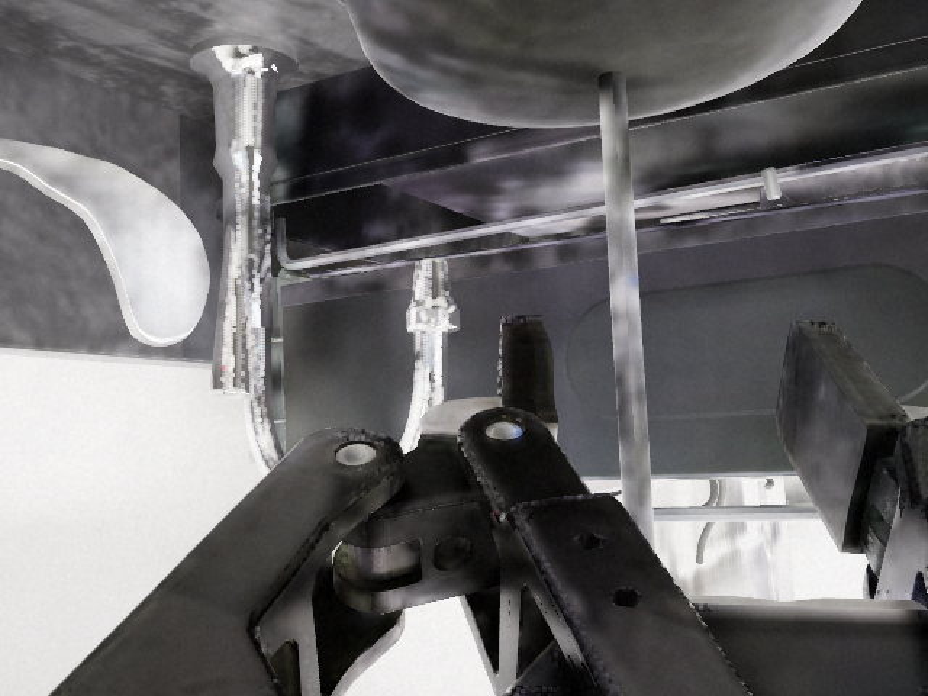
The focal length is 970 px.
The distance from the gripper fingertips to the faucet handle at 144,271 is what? about 16.0 centimeters
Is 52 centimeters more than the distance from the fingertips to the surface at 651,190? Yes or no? yes
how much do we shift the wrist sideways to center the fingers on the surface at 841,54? right 6.7 centimeters
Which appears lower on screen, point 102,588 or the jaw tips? point 102,588
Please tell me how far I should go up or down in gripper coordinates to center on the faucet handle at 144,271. down 2.1 centimeters
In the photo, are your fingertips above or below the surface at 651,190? below
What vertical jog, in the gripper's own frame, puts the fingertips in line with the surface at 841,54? up 3.4 centimeters
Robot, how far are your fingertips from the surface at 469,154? about 17.0 centimeters
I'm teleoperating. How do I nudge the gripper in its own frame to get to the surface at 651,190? right 5.6 centimeters; down 6.8 centimeters; forward 34.4 centimeters
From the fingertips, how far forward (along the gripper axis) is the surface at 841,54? about 12.5 centimeters
